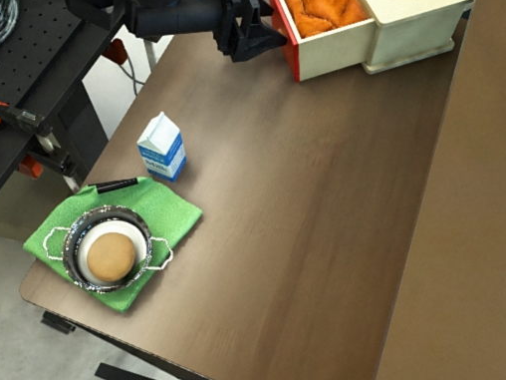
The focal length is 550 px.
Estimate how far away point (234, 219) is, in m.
0.694
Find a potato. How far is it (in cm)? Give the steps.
Position in the image: (111, 259)
Endpoints: (111, 232), (111, 282)
Span in the image = 282 − 232 = 50 px
Physical span ≈ 5.6 cm
Distance from the camera = focal length × physical span ÷ span in the image = 550 × 5.6 ÷ 50 = 61.6 cm
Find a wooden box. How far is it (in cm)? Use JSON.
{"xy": [419, 16], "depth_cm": 73.6}
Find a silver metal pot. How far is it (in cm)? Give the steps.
Position in the image: (116, 216)
Endpoints: (88, 211), (125, 287)
Span in the image = √((125 − 88)² + (287 − 211)²) = 85 px
Physical span ≈ 9.9 cm
Distance from the camera = focal length × physical span ÷ span in the image = 550 × 9.9 ÷ 85 = 64.1 cm
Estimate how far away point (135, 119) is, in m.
0.761
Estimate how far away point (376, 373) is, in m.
0.494
